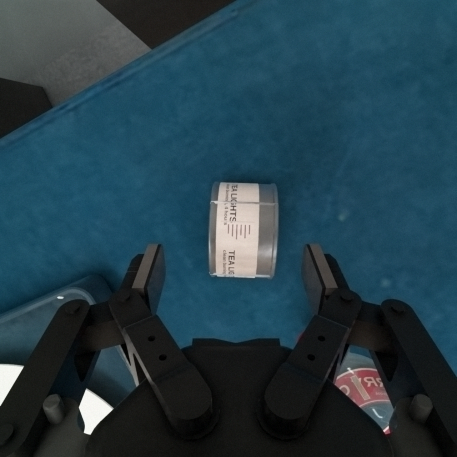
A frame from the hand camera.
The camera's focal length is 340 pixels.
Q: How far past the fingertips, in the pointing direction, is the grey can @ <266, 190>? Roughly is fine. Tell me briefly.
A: Still 3 centimeters.
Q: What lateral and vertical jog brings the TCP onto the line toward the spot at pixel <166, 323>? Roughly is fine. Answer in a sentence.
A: The offset is 5 centimeters to the left and 9 centimeters down.
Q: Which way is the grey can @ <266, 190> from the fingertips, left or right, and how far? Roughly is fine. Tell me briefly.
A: Probably 2 centimeters to the right.
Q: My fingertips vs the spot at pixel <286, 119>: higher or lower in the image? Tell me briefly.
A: The fingertips are lower in the image.
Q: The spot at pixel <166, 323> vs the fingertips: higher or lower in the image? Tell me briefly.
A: The spot at pixel <166, 323> is lower in the image.
